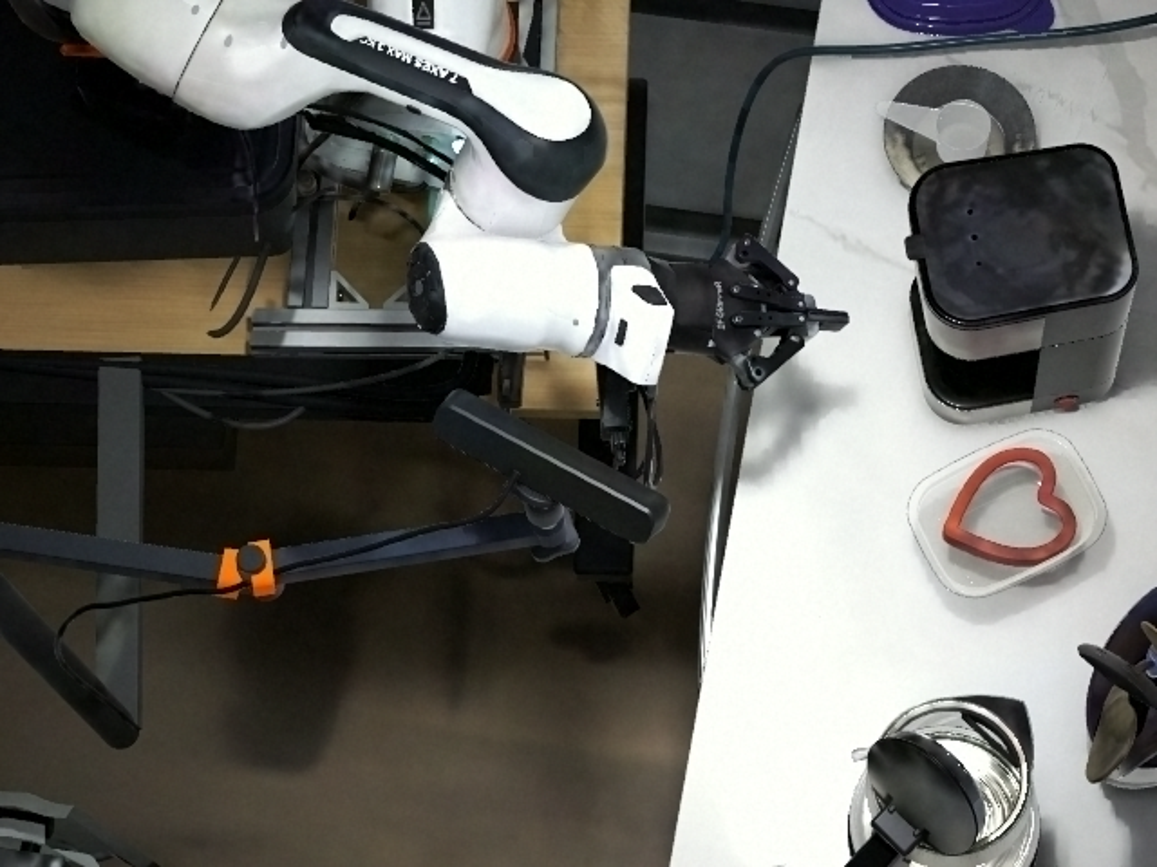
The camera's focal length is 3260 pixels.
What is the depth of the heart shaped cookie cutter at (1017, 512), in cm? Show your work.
True span ~ 10.2 cm
Endpoints: (992, 563), (1046, 455)
Apparent span = sqrt((1046 - 992)**2 + (563 - 455)**2) = 121 px
Depth = focal length * true span / apparent span = 3260 * 10.2 / 121 = 274.8 cm
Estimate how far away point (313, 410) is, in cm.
305.4
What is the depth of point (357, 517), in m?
3.784
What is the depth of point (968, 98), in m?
2.893
